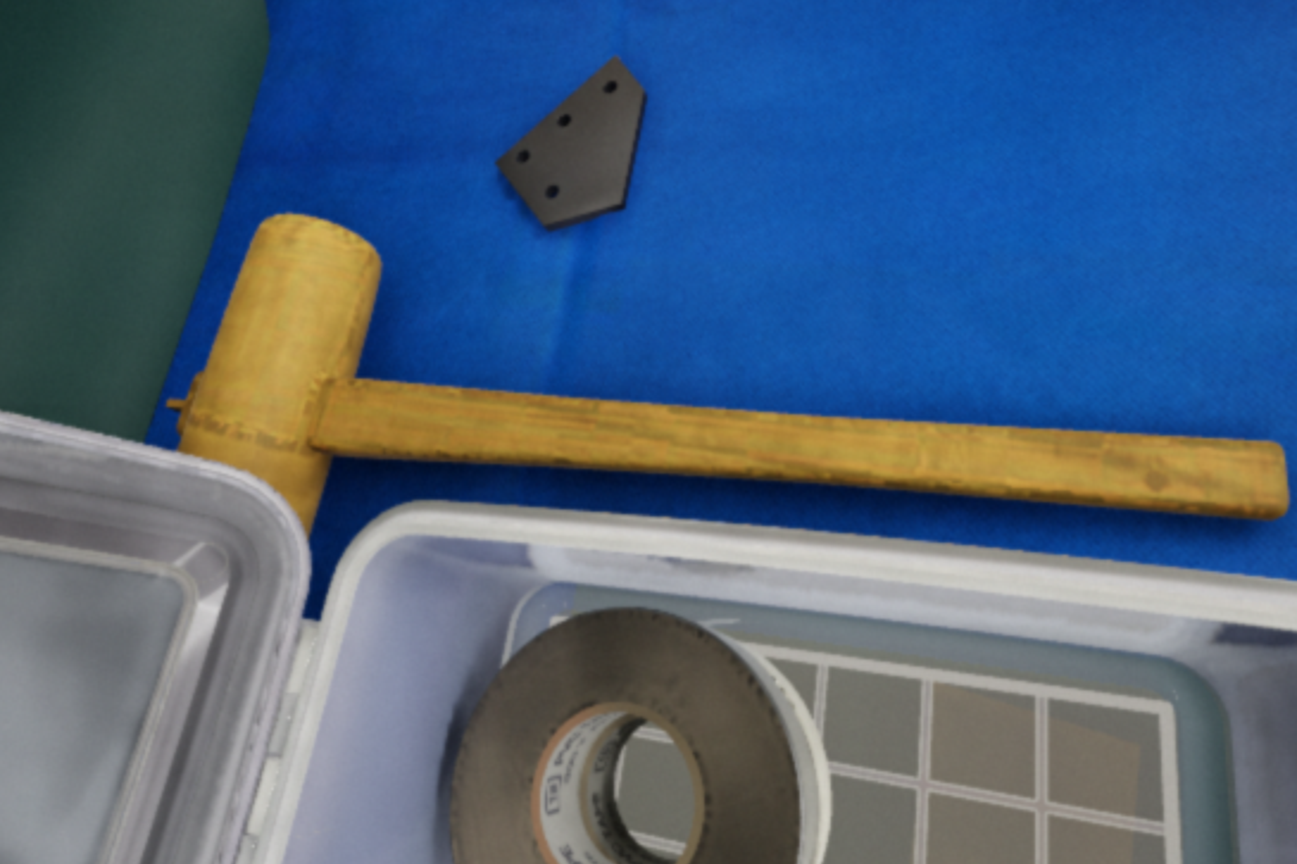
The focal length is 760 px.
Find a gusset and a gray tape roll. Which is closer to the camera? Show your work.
Gusset: pixel (596, 129), depth ≈ 26.1 cm
Gray tape roll: pixel (772, 793), depth ≈ 14.3 cm
Comparison: 14.3 < 26.1
Answer: gray tape roll
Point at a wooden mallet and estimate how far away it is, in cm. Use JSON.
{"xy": [267, 384], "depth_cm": 22.1}
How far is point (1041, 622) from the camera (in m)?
0.142
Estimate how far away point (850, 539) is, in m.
0.121
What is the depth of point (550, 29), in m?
0.289
